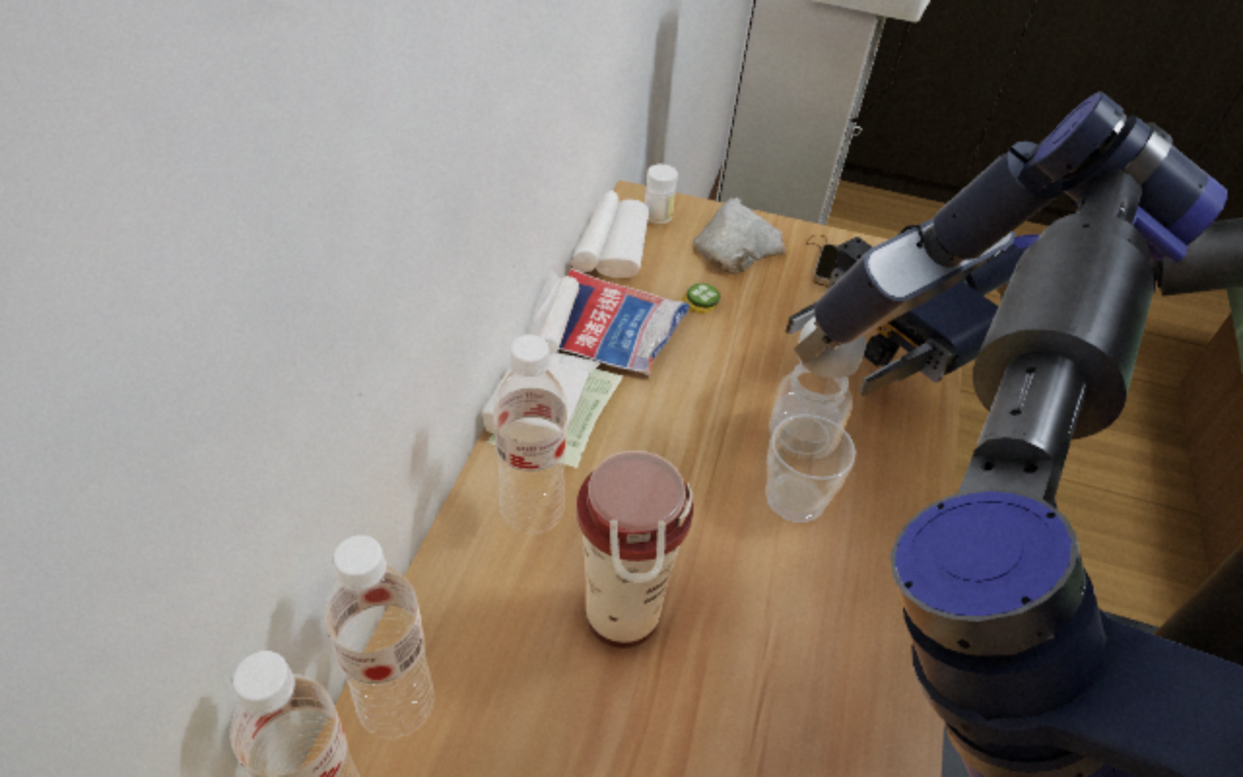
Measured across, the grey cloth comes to 8.4 cm.
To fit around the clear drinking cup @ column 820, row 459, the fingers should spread 7.4 cm.
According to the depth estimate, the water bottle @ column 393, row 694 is 66.0 cm from the camera.
